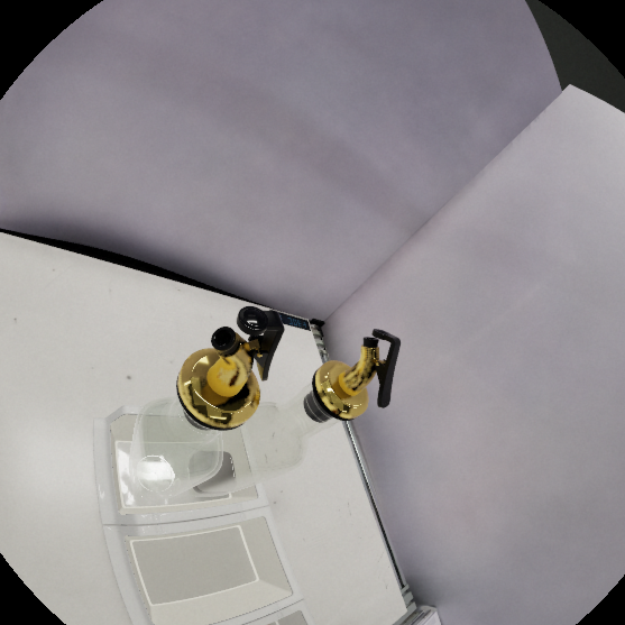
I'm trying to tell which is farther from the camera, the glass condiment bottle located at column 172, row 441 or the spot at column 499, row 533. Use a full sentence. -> When the glass condiment bottle located at column 172, row 441 and the spot at column 499, row 533 are compared by camera distance, the farther is the spot at column 499, row 533.
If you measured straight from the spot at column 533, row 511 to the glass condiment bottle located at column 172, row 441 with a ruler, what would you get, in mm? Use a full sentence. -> The Euclidean distance from the spot at column 533, row 511 to the glass condiment bottle located at column 172, row 441 measures 508 mm.
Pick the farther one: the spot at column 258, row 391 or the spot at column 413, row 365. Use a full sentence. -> Of the spot at column 258, row 391 and the spot at column 413, row 365, the one with the larger depth is the spot at column 413, row 365.
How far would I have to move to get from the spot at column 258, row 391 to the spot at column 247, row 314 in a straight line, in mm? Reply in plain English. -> Straight-line distance, the spot at column 258, row 391 to the spot at column 247, row 314: 48 mm.
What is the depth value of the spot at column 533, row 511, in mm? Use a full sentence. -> The camera depth at the spot at column 533, row 511 is 241 mm.
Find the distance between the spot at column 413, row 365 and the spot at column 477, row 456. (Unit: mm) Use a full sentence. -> Between the spot at column 413, row 365 and the spot at column 477, row 456, the distance is 218 mm.
